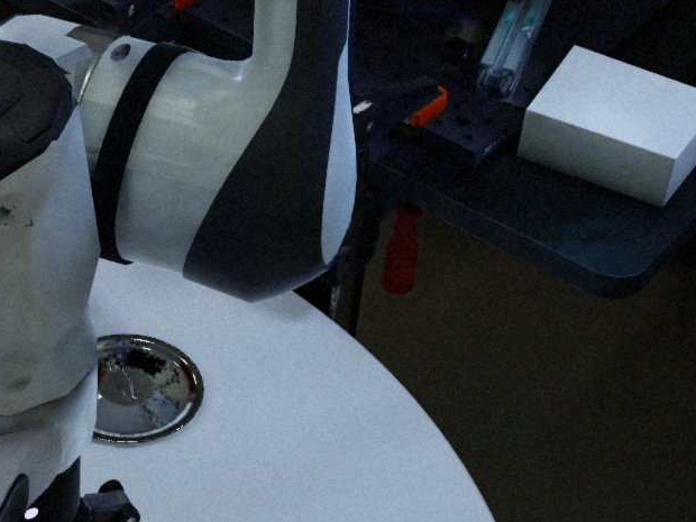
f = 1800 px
Input: If you stretched a string from point column 411, row 402 straight to the white box at pixel column 631, row 115, how long would it be (m)? Leave out the unit.
Output: 0.239
Input: Identify whichever of the white box at pixel column 631, row 115 and point column 74, row 181 lies farther from the camera.
Output: white box at pixel column 631, row 115
Input: Tell me which of point column 101, row 240 and point column 355, row 482 sits nearer to the lens.
Output: point column 101, row 240
Input: Give me the range from the camera to point column 411, row 402. Measure in m. Leave out the unit.
Output: 1.184
Input: Compute the norm of the vector from point column 101, row 240 to point column 582, row 396. Measure in m. Leave out the unit.
Output: 1.564
Input: Which is the more faraway one, point column 582, row 396 or point column 89, row 313?
Output: point column 582, row 396
Input: distance camera point column 411, row 99
Measure in m. Leave out the unit.
Output: 1.189
